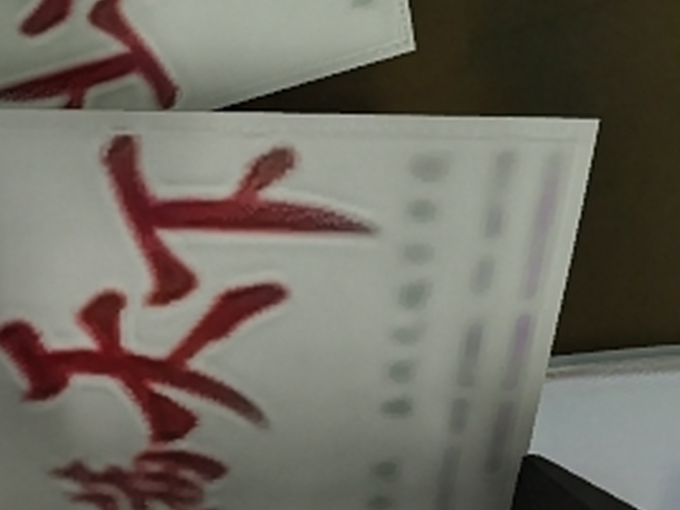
What's the camera depth reading for the spot at (214, 211) (centimeters)?
Answer: It's about 9.5 centimeters away.
The spot at (252, 72) closer than the spot at (168, 503)?
Answer: No.
Checking: how far is the spot at (430, 166) from my camera right now (centimeters)?
Answer: 9.6 centimeters.
